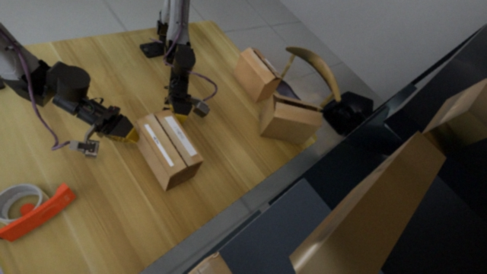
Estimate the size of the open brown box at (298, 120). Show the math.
Actual size ≈ 24.1 cm
Endpoints: (259, 113), (321, 125)
Size in the image = √((321 − 259)² + (125 − 113)²) = 63 px
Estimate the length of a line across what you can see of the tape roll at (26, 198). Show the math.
Actual size ≈ 10.2 cm
Endpoints: (18, 184), (41, 223)
Size in the image = √((41 − 18)² + (223 − 184)²) = 45 px
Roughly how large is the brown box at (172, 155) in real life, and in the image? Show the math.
Actual size ≈ 20.7 cm
Endpoints: (147, 115), (187, 180)
Size in the image = √((187 − 147)² + (180 − 115)²) = 76 px
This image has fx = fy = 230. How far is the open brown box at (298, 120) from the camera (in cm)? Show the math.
Distance = focal length × actual size ÷ size in the image = 230 × 24.1 ÷ 63 = 88.0 cm
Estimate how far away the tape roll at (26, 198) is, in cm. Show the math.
Distance = focal length × actual size ÷ size in the image = 230 × 10.2 ÷ 45 = 52.1 cm
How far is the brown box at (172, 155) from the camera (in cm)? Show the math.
Distance = focal length × actual size ÷ size in the image = 230 × 20.7 ÷ 76 = 62.6 cm
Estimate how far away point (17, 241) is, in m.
0.502
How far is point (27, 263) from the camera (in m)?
0.490
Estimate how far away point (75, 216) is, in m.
0.561
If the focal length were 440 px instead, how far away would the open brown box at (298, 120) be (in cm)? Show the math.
Distance = focal length × actual size ÷ size in the image = 440 × 24.1 ÷ 63 = 168.3 cm
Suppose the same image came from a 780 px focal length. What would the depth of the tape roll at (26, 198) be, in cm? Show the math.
Distance = focal length × actual size ÷ size in the image = 780 × 10.2 ÷ 45 = 176.8 cm
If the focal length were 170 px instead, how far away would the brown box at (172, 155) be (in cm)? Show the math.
Distance = focal length × actual size ÷ size in the image = 170 × 20.7 ÷ 76 = 46.3 cm
